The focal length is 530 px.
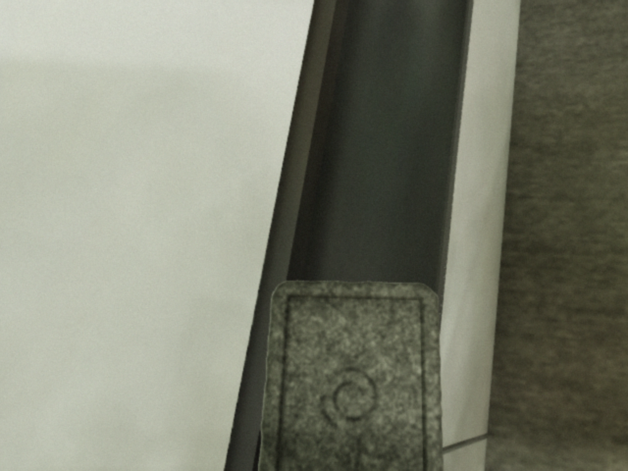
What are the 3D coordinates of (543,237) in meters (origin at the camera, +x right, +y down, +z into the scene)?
(0.466, 0.005, 1.070)

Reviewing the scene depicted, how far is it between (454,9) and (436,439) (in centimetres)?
21.1

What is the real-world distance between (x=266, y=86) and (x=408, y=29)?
86 mm

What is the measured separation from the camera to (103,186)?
0.161 meters

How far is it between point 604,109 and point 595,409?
1.983 feet

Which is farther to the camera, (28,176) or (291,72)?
(291,72)

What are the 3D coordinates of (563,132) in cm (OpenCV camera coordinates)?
(53.0, -21.8, 111.5)

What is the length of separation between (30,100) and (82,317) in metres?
0.061

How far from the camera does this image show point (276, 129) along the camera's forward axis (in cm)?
25.0

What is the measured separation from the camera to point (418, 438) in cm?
14.2

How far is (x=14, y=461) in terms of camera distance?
0.456ft

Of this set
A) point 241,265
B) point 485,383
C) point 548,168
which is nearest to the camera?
point 241,265

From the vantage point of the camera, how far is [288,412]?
0.147 metres

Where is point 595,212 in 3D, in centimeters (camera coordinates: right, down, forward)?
(55.9, -4.6, 104.3)

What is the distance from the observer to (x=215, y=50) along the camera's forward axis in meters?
0.206

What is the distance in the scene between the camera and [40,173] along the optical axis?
5.60 inches

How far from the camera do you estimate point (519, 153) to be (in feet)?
3.744

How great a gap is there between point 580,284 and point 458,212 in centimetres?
50.3

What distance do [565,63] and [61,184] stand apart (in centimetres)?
124.3

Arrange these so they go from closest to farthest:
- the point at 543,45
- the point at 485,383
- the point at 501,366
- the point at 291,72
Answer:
the point at 291,72 < the point at 485,383 < the point at 501,366 < the point at 543,45

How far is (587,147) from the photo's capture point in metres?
1.086

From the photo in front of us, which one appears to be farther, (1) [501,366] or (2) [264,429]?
(1) [501,366]

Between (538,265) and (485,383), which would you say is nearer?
(485,383)
